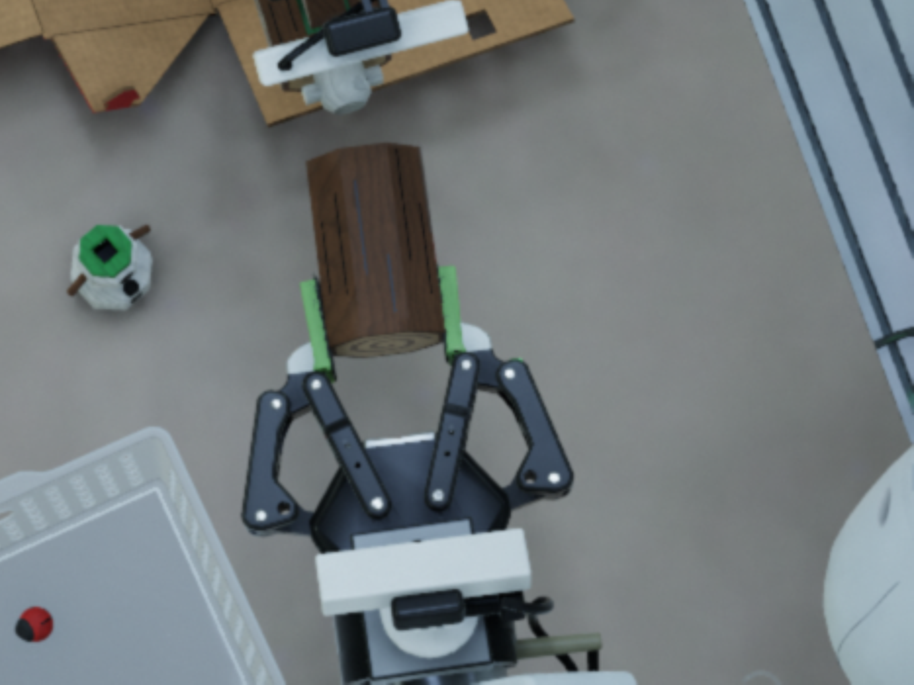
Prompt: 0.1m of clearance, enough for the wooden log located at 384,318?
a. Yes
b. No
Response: a.

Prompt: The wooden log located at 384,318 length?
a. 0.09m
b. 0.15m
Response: a.

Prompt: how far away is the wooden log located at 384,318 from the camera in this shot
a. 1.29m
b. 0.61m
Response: a.

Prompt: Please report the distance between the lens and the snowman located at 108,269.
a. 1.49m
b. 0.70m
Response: a.

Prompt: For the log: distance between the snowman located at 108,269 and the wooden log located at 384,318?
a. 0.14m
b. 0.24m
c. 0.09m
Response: b.

